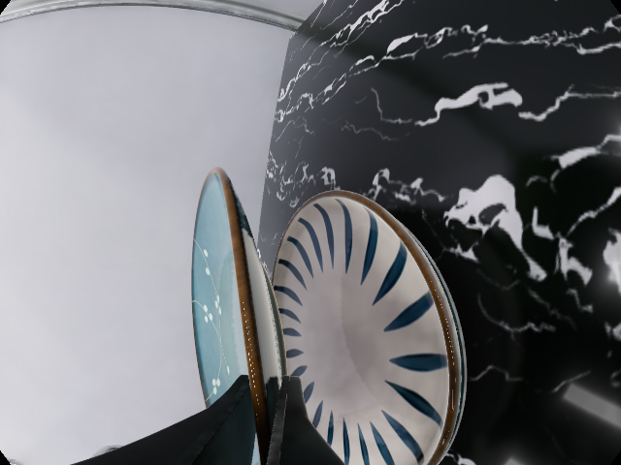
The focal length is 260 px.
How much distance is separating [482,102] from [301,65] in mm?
286

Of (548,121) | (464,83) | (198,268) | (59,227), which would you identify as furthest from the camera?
(59,227)

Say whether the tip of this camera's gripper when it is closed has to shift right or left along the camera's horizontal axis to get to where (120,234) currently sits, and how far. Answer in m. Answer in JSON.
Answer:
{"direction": "left", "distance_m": 0.284}

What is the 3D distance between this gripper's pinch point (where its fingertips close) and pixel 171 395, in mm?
518

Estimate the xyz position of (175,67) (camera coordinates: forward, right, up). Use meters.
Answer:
(0.315, -0.213, 0.260)

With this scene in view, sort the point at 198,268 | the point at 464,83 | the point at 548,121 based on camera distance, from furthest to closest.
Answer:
the point at 198,268
the point at 464,83
the point at 548,121

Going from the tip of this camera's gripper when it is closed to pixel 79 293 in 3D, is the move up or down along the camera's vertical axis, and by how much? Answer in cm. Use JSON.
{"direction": "down", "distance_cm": 3.9}

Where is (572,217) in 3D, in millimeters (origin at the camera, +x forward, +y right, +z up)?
(61, 96, 6)

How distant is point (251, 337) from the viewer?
0.060 metres

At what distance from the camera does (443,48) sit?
0.366ft

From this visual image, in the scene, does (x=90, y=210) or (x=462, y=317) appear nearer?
(x=462, y=317)

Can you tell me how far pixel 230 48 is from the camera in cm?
34.4

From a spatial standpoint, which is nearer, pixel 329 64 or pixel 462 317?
pixel 462 317

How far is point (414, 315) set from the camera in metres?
0.104

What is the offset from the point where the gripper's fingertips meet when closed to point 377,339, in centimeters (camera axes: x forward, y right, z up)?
(5.1, 4.8, 0.7)

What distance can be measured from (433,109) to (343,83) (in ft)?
0.382

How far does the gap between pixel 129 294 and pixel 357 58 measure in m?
0.457

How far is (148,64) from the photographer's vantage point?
0.968 feet

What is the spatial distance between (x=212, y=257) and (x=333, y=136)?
0.488ft

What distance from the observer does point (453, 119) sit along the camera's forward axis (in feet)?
0.369

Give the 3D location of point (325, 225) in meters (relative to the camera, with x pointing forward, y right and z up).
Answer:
(0.176, 0.010, 0.005)

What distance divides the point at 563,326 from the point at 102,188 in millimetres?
493

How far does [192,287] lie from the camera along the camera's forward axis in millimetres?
234

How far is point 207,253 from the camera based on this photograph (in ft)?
0.690

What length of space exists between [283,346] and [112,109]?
1.370ft

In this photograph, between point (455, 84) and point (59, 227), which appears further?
point (59, 227)

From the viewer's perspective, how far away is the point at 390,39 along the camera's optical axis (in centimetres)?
15.2
